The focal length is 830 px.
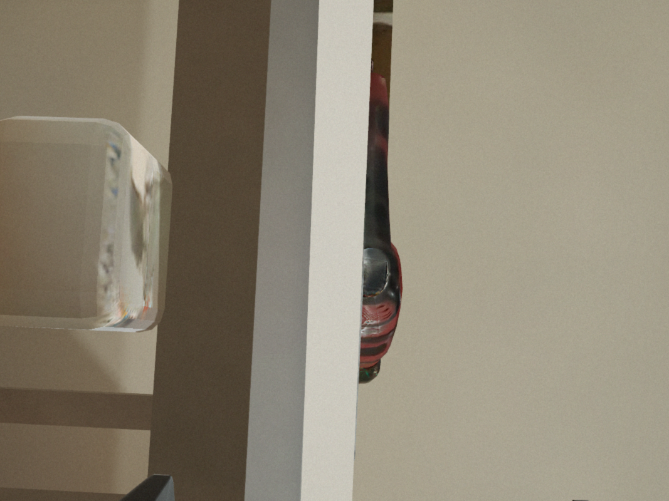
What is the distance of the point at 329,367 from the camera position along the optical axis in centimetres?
26.3

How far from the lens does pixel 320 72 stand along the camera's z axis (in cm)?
25.4

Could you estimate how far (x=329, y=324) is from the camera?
0.857 ft

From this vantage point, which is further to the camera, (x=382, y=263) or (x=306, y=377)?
(x=382, y=263)

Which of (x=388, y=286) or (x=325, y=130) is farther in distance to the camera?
(x=388, y=286)

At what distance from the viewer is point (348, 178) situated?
257 mm

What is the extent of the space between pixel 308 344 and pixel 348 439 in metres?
0.033

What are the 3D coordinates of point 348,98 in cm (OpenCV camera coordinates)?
(0.4, -4.7, 25.4)

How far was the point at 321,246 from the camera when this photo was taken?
0.259m

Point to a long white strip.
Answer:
(335, 98)

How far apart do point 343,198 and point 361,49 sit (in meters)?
0.046

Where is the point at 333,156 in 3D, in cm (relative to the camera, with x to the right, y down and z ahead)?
(0.0, -2.9, 25.6)

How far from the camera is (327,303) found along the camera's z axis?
0.855 ft

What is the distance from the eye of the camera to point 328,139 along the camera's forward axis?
10.07 inches

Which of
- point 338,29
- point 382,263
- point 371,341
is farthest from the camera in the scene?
point 371,341

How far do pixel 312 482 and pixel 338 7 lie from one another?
15.0 centimetres

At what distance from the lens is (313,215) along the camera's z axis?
0.847 ft

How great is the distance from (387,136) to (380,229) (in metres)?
0.075
